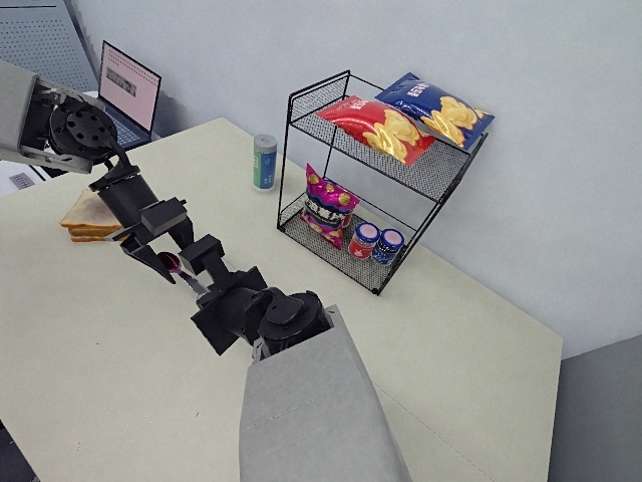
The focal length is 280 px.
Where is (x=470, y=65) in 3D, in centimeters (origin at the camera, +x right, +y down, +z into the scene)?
(27.0, -31.5, 50.5)

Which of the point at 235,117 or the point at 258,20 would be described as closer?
the point at 258,20

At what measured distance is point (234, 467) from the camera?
42.2cm

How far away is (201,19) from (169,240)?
686mm

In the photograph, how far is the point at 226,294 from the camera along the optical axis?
0.353 metres

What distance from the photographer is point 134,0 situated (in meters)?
0.977

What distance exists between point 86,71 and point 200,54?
2.938 feet

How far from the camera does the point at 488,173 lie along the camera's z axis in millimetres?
585

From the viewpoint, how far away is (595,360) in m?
0.626

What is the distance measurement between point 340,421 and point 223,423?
0.390 m

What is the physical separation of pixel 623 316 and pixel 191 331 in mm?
869

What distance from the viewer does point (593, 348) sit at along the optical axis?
65.1cm

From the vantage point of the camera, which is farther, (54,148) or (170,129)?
(170,129)

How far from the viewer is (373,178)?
768 mm

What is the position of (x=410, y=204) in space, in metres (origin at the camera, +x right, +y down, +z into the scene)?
(0.237, -0.097, 0.741)

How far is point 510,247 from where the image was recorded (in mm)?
641

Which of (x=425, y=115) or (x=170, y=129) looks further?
(x=170, y=129)
